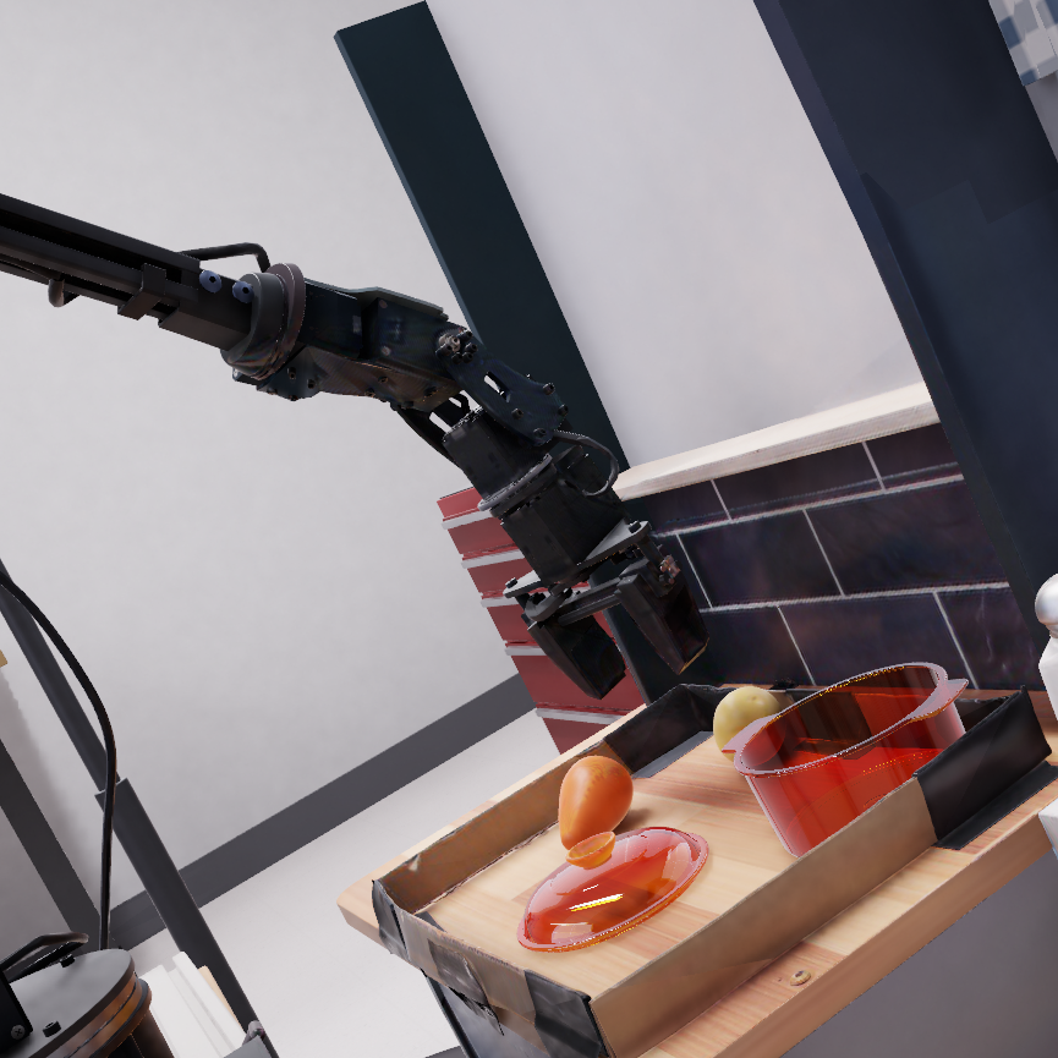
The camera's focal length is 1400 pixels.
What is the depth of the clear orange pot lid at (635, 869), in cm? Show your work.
Physical span ≈ 8.4 cm
Endpoints: (517, 929), (701, 837)
Span in pixels = sqrt((701 - 517)^2 + (929 - 837)^2) = 206 px
Depth = focal length * physical span / span in pixels = 1400 * 8.4 / 206 = 57.1 cm
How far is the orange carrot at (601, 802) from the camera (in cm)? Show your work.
Physical span ≈ 3.3 cm
Endpoints: (558, 802), (631, 802)
Span in pixels = 631 - 558 = 73 px
Depth = focal length * physical span / span in pixels = 1400 * 3.3 / 73 = 63.3 cm
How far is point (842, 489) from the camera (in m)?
0.616
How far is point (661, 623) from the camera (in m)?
0.597
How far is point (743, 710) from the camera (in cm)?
62.5
